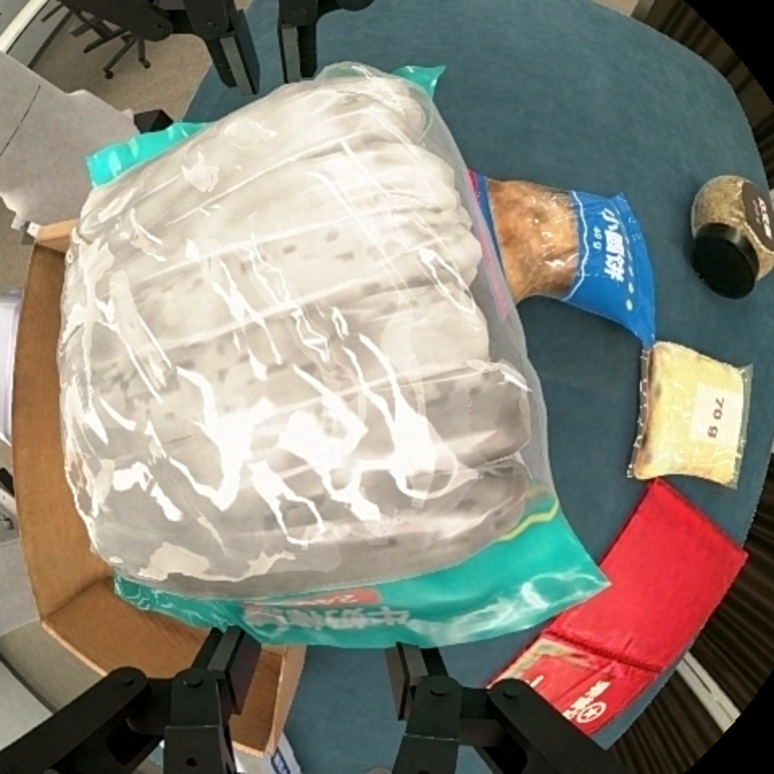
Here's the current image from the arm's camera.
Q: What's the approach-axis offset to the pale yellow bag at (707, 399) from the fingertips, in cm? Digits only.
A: 6.5
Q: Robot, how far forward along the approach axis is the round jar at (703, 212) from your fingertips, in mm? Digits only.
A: 53
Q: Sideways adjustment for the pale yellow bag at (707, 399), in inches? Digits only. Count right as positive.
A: +11.3
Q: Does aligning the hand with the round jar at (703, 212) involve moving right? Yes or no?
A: Yes.
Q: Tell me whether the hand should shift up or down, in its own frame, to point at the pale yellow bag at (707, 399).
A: up
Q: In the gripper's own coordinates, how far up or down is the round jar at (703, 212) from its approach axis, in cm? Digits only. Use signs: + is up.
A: +23.2
